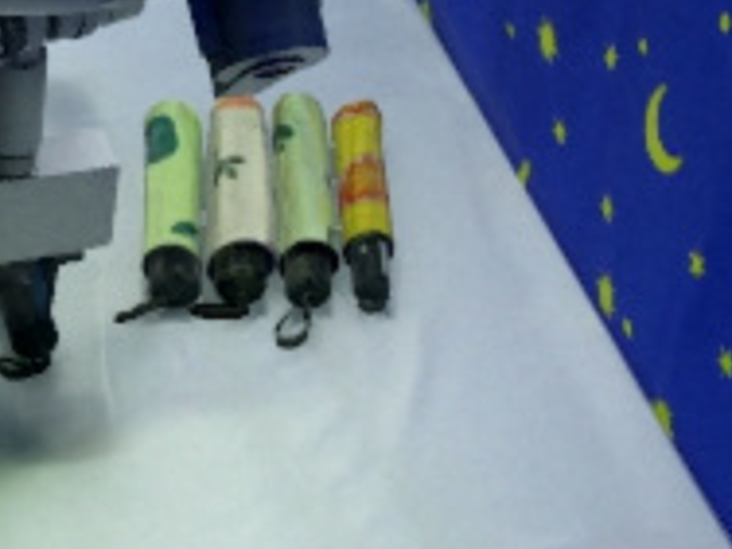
Can you tell if the folded umbrella near <169, 282> is more than 0.8 m away from the camera?
Yep.
If you stretched a string from the pale green umbrella near <313, 262> straight to pixel <274, 329>, how long would it be? [m]
0.07 m or so.
So how far is the light green cylinder near <177, 204> from the cream umbrella near <231, 290>? [m]
I get 0.10 m.
Camera-to-light green cylinder near <177, 204> range? [m]
I'd estimate 1.54 m.
